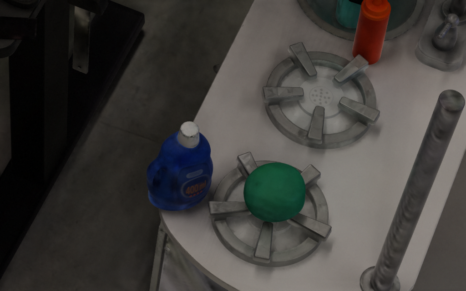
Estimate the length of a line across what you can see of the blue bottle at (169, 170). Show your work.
True size ≈ 7.4 cm
Endpoints: (146, 170), (212, 170)
Size in the image = 212 - 146 = 66 px
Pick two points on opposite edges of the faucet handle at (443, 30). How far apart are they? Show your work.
True size ≈ 2.6 cm
Endpoints: (436, 27), (457, 36)
Size in the image = sqrt((457 - 436)^2 + (36 - 27)^2) = 23 px
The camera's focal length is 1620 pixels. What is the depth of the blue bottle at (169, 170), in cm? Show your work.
Depth = focal length * true size / size in the image = 1620 * 7.4 / 66 = 181.6 cm
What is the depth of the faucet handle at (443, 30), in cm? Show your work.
Depth = focal length * true size / size in the image = 1620 * 2.6 / 23 = 183.1 cm
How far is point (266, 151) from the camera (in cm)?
185.2
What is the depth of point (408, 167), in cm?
186.3
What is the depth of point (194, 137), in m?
1.701
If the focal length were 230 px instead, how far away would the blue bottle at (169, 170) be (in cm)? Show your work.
Depth = focal length * true size / size in the image = 230 * 7.4 / 66 = 25.8 cm
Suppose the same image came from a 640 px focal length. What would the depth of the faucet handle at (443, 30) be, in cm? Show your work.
Depth = focal length * true size / size in the image = 640 * 2.6 / 23 = 72.3 cm
